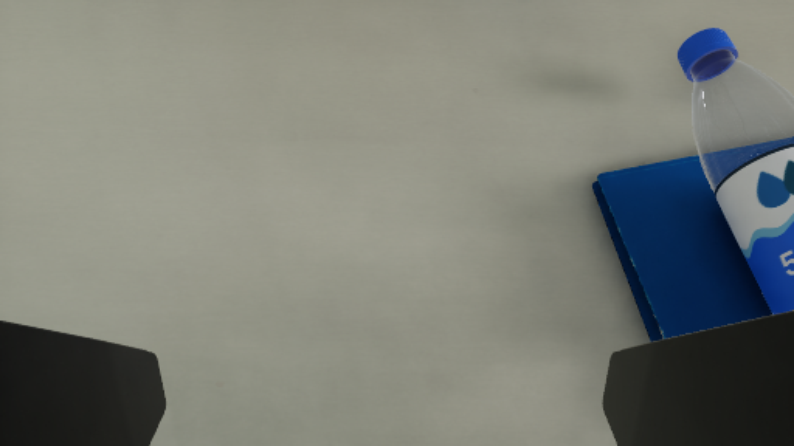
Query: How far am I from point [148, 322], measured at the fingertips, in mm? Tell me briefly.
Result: 306 mm away.
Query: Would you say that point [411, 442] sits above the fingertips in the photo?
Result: No.
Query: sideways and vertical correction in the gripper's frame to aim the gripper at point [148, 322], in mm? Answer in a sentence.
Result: It's 142 mm left and 149 mm down in the gripper's frame.
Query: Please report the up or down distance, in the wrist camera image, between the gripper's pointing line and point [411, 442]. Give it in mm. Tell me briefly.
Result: I'd say 190 mm down.
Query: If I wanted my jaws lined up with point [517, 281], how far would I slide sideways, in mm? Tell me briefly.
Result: 74 mm right or so.
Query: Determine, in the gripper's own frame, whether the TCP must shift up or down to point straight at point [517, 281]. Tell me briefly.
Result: It's down in the gripper's frame.
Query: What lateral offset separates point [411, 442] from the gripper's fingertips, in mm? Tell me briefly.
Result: Looks like 10 mm right.
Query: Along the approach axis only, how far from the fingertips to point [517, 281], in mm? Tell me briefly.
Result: Around 247 mm forward.
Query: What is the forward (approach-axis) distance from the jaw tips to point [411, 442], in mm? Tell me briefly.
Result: Roughly 175 mm ahead of the tips.
